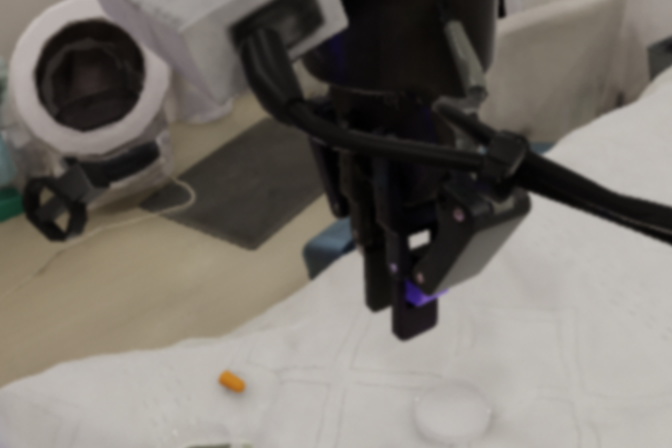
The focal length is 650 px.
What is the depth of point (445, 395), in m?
0.59
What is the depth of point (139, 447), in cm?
55.0
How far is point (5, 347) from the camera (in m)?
1.67
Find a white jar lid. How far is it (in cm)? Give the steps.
Pixel: (461, 419)
Edge pixels: (416, 411), (490, 411)
Size in the image = 490 - 416 = 74 px
Actual size ≈ 6.6 cm
Distance = focal length · actual size / size in the image = 650 · 6.6 / 74 = 58.0 cm
